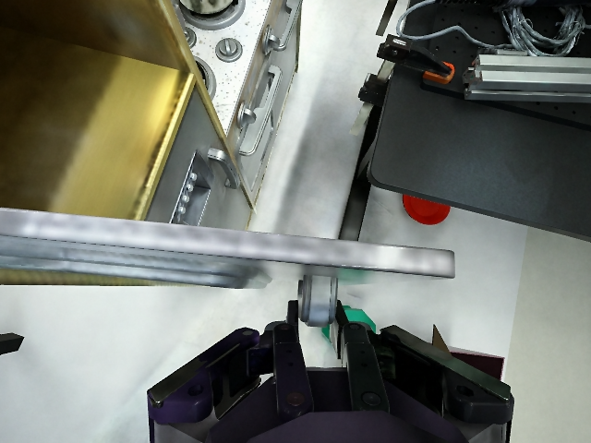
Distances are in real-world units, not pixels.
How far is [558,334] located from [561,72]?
1.04 metres

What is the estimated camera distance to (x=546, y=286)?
109.1cm

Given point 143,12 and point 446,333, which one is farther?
point 446,333

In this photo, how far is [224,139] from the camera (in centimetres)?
56.1

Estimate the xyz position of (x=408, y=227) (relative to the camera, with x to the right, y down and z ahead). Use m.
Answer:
(0.416, 0.022, 1.123)

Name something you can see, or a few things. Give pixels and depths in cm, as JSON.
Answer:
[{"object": "grey cable", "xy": [521, 29], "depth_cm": 43.1}, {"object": "appliance door", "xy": [362, 266], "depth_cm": 9.6}]

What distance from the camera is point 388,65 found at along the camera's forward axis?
1.443 ft

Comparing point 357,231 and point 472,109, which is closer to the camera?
point 472,109

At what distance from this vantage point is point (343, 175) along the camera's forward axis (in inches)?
45.62

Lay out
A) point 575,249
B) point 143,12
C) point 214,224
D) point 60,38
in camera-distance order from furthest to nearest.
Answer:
point 575,249
point 214,224
point 60,38
point 143,12

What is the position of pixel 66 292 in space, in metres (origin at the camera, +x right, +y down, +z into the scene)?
(-0.780, 0.241, 1.041)

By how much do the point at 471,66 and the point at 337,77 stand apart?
2.947 feet

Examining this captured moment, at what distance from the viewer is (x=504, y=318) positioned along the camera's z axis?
106.3 cm

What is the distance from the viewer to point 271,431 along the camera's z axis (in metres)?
0.07

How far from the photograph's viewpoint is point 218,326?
103.1cm

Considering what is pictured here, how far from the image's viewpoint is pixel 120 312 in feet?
3.38

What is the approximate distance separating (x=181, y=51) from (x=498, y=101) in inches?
16.54

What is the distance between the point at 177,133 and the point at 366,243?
1.191 ft
